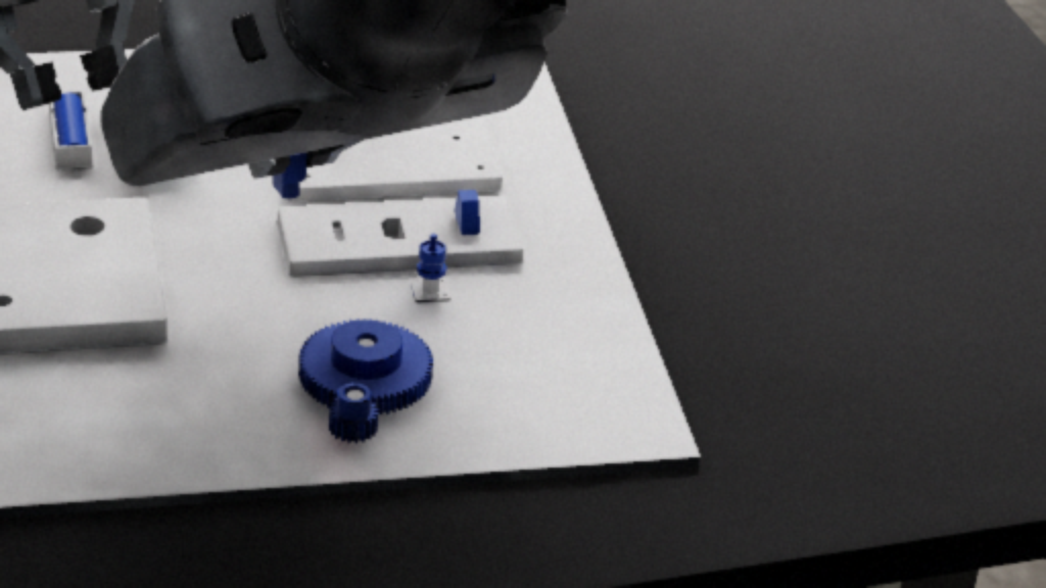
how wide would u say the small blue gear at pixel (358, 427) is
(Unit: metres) 0.02 m.
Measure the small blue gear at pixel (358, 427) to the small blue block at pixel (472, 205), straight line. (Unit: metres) 0.17 m.
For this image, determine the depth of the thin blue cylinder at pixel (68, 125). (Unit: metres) 1.43 m.
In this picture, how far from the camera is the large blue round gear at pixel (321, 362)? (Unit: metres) 1.29 m.
